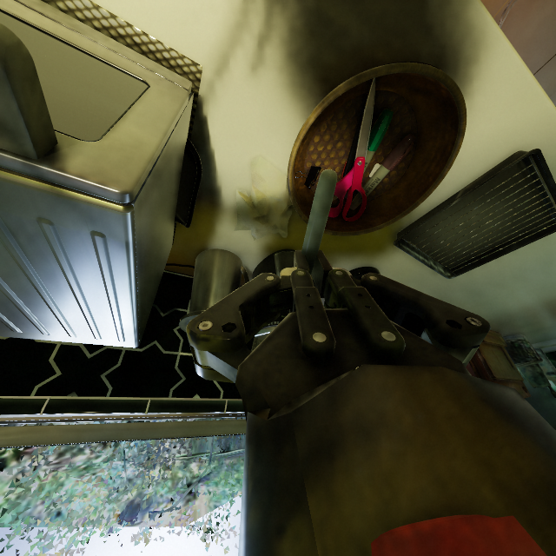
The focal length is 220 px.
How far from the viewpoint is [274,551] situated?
1.33 inches

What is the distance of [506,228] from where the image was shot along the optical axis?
1.698 feet

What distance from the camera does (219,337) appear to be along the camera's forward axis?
0.277ft

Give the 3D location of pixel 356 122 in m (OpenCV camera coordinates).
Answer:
(0.116, -0.229, 0.323)

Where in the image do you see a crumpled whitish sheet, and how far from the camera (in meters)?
(275, 213), 0.445 meters

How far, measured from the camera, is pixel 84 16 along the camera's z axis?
0.233m

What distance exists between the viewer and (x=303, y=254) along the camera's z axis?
0.160m

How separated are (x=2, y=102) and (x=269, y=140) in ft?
0.987

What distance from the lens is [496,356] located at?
102.2 centimetres

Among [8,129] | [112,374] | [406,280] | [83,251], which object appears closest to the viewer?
[8,129]

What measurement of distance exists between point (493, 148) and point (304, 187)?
0.319 metres

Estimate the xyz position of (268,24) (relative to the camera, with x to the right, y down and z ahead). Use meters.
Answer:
(-0.010, -0.282, 0.244)

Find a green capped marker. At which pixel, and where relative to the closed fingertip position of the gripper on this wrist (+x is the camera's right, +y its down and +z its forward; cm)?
[380, 122], offset (12.2, -20.6, 13.3)

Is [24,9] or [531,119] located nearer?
[24,9]

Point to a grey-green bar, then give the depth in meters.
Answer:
(314, 219), 0.133 meters

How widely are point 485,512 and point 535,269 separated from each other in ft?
3.284

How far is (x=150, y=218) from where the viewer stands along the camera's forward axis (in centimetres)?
20.1

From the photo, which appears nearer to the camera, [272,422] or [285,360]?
[272,422]

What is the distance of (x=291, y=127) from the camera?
328 millimetres

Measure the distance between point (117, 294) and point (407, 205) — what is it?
454mm
